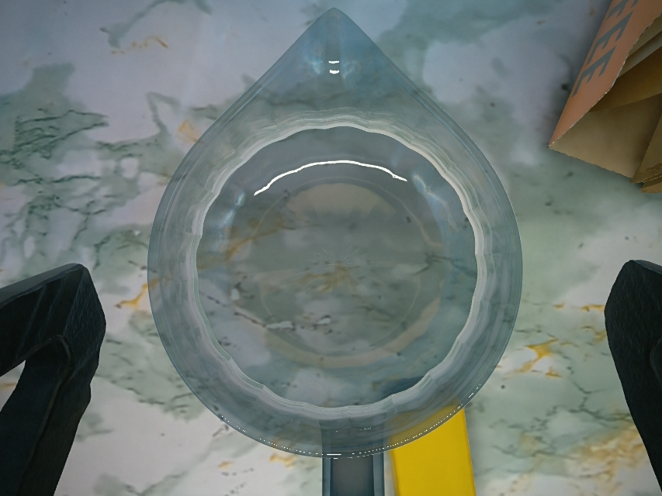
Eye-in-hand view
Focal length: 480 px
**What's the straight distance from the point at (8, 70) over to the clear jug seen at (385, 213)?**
16.4cm

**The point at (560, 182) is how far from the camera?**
19.0cm

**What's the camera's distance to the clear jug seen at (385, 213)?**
18.8cm

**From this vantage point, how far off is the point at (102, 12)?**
19.7cm

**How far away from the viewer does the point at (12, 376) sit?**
19.3cm

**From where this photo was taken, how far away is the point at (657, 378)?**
7.5cm

